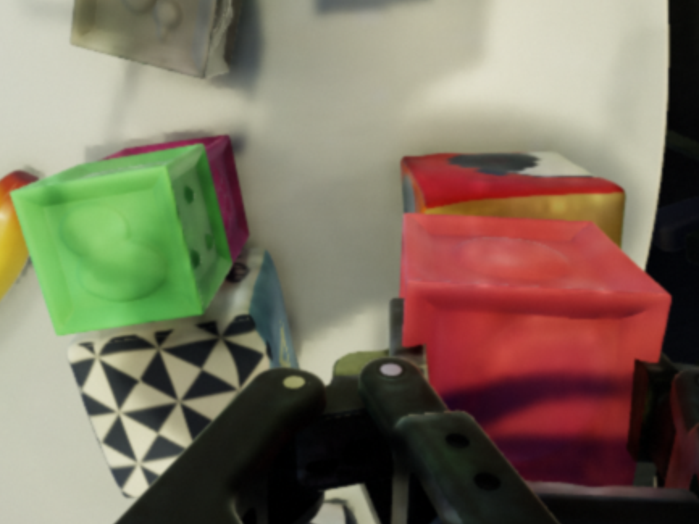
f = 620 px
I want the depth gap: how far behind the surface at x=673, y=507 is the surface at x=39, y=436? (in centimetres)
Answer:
27.3
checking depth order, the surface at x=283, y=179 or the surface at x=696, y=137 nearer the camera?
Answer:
surface at x=283, y=179
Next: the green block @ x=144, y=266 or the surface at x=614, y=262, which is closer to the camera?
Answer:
surface at x=614, y=262
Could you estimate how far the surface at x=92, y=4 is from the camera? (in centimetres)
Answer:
23.7
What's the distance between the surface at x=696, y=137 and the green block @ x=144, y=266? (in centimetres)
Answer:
106.1
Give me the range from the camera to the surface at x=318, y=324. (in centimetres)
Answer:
33.8
